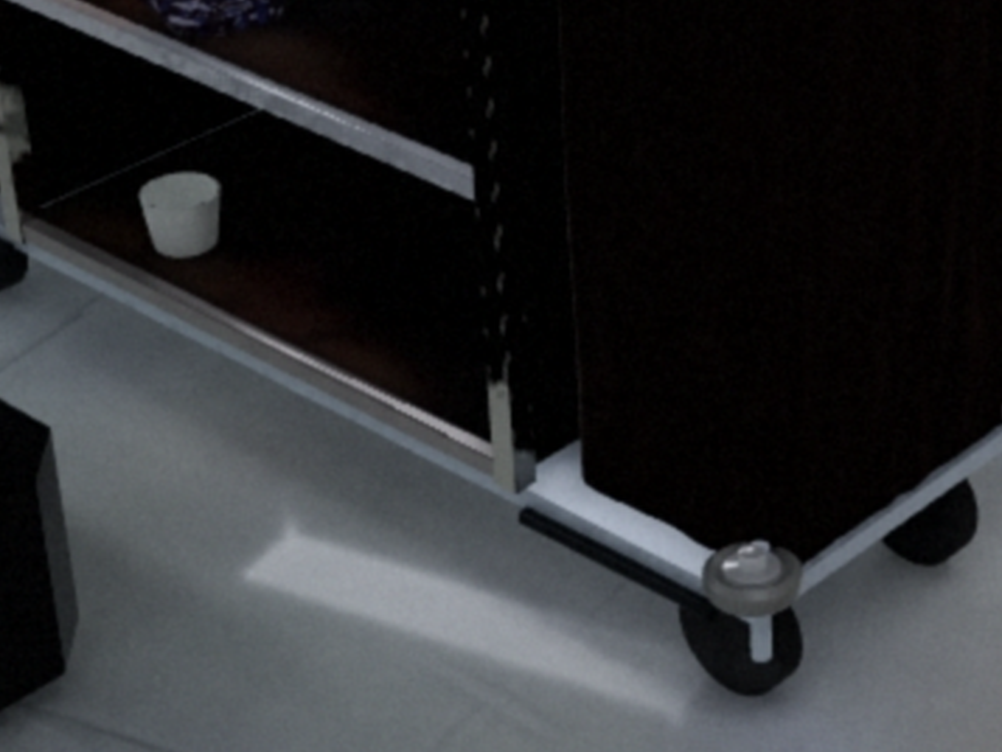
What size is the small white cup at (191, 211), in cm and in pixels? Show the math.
Physical size ≈ 7.4 cm
Opposite edges: (148, 224), (218, 204)
Size in pixels = sqrt((218 - 148)^2 + (224 - 204)^2) = 73 px
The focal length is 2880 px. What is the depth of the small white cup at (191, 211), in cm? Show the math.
Depth = focal length * physical size / size in pixels = 2880 * 7.4 / 73 = 291.9 cm
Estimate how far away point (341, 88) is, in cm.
265.3
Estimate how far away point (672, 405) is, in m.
2.49
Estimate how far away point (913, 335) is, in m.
2.54
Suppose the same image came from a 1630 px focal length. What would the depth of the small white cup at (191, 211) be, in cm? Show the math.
Depth = focal length * physical size / size in pixels = 1630 * 7.4 / 73 = 165.2 cm
